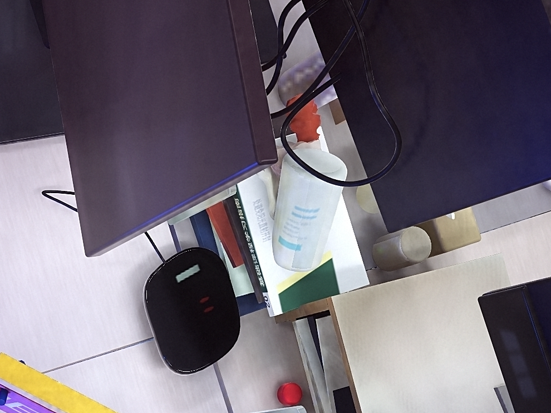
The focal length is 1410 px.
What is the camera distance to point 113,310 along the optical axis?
134.4 centimetres

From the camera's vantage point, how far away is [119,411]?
4.356 ft

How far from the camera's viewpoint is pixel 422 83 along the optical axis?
3.794 feet

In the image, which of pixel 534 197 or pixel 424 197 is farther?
pixel 534 197

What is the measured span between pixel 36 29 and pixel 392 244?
413 millimetres

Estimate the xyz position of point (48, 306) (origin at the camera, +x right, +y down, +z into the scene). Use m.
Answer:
(-0.213, 0.094, 1.318)

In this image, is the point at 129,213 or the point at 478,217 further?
the point at 478,217

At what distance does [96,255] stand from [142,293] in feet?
0.935

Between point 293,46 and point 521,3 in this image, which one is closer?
point 521,3

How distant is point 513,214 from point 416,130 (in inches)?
15.88

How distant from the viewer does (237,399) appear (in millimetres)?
1379

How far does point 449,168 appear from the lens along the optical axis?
1.159m

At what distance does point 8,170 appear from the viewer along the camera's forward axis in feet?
4.353

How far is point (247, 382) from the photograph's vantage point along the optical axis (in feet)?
4.549

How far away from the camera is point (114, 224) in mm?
1009

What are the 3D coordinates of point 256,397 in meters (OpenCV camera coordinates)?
(-0.019, 0.188, 1.387)

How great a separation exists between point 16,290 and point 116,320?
3.91 inches
